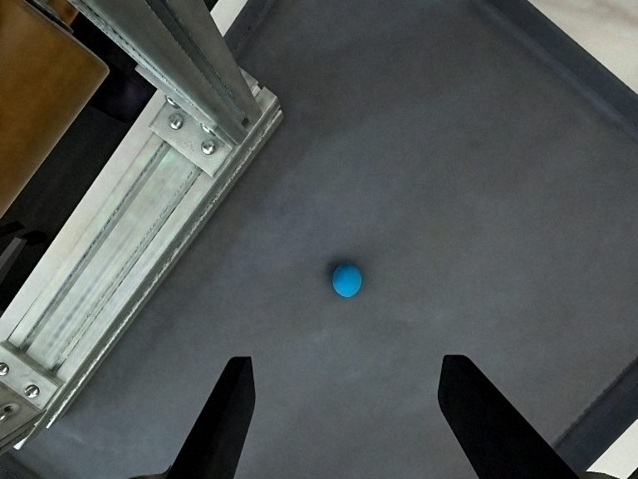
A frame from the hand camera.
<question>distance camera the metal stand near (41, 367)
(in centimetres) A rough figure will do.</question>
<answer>21 cm</answer>
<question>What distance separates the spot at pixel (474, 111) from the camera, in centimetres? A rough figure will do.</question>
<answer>22 cm</answer>
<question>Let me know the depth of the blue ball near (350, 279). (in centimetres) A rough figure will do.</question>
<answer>21 cm</answer>
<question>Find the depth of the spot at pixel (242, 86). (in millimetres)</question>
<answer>150 mm</answer>
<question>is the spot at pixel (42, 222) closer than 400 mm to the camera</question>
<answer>nope</answer>
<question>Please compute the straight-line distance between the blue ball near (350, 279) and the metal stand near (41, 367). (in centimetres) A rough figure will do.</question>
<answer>34 cm</answer>
